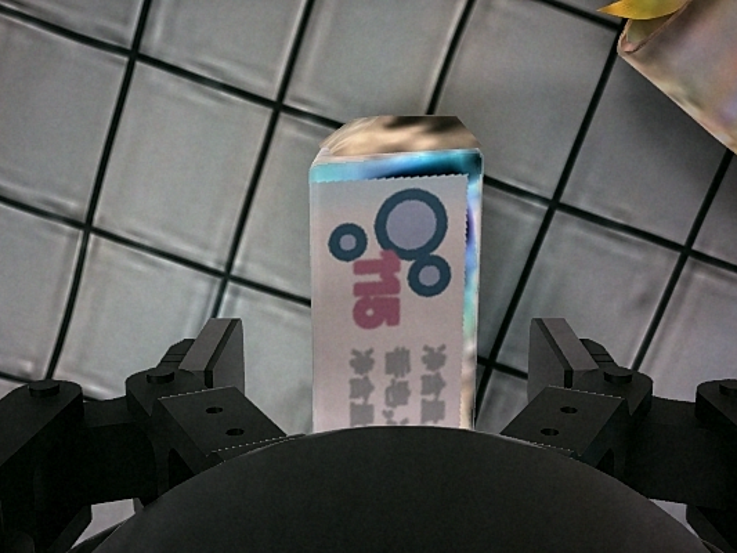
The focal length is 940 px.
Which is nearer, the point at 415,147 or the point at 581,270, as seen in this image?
the point at 415,147

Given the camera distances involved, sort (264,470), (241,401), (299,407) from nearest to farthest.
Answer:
1. (264,470)
2. (241,401)
3. (299,407)

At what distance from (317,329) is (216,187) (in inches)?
2.44

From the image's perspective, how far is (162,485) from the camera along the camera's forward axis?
147 millimetres

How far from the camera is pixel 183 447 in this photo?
133mm

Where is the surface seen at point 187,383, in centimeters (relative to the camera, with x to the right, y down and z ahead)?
(-3.1, 1.8, 16.3)

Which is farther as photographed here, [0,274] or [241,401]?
[0,274]

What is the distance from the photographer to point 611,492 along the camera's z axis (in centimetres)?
7.8

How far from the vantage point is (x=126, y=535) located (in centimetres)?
7.8

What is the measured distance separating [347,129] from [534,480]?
152mm

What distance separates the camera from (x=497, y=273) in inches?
9.76

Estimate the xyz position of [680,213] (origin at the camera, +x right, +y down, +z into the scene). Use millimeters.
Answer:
(81, -16, 244)

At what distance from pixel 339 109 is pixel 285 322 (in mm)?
58

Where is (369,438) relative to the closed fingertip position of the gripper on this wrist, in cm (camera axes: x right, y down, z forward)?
(-0.4, -0.6, -13.2)

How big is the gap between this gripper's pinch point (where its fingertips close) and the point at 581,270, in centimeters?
6.7

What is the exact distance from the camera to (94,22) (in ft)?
0.766

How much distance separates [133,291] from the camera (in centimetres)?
25.0

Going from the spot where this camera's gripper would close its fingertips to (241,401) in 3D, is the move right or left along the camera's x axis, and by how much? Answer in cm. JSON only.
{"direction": "left", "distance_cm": 2.3}

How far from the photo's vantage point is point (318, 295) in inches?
7.79

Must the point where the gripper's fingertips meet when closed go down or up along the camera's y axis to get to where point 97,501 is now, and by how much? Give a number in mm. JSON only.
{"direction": "down", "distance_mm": 19}

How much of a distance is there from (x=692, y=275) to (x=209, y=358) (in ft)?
0.443

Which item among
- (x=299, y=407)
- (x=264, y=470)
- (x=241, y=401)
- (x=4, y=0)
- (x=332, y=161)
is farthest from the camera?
(x=299, y=407)

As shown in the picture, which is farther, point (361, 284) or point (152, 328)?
point (152, 328)

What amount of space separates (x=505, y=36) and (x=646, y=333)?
3.42 inches

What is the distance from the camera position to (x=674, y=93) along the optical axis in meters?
0.209

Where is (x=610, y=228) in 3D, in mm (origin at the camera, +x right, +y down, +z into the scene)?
(63, -12, 245)

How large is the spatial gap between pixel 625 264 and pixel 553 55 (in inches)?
2.26
